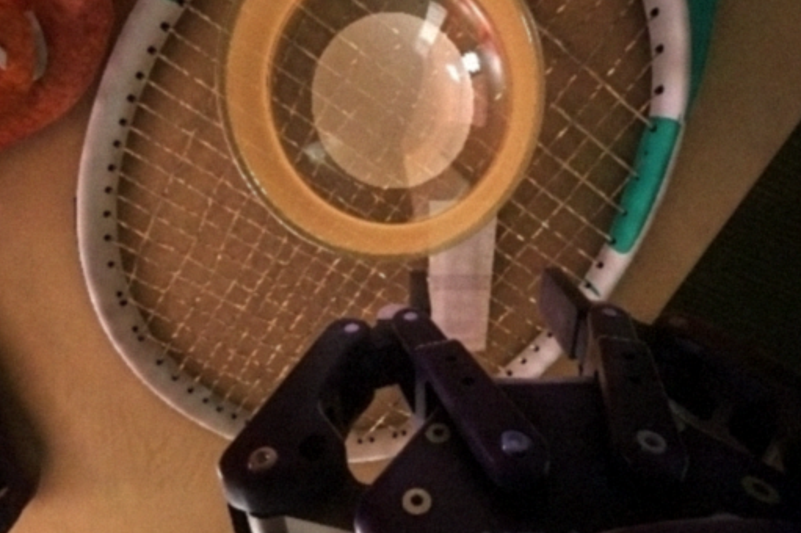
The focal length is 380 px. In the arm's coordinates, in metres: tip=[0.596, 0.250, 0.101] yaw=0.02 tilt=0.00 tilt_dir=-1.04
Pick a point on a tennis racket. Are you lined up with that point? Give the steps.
Tennis racket: at (119, 319)
Spot straight below the gripper: (466, 250)
Offset right in the picture ≈ -0.199 m
Offset up in the picture ≈ -0.038 m
Picture right, in the arm's axes = (cos(yaw), sin(yaw)) = (cos(0.02), sin(0.02)) = (1.000, 0.020)
Picture up, in the arm's axes = (-sin(yaw), cos(yaw)) = (-0.020, 1.000)
Move = offset right × picture right + offset up × picture up = -0.199 × (1.000, 0.020) + (-0.038) × (-0.020, 1.000) = (-0.198, -0.042) m
New position = tip + move = (0.596, 0.250) + (-0.198, -0.042) = (0.398, 0.208) m
Distance to move = √((-0.198)² + (-0.042)²) = 0.202 m
Lined up (within 0.02 m)? 0.202 ≥ 0.02, so no
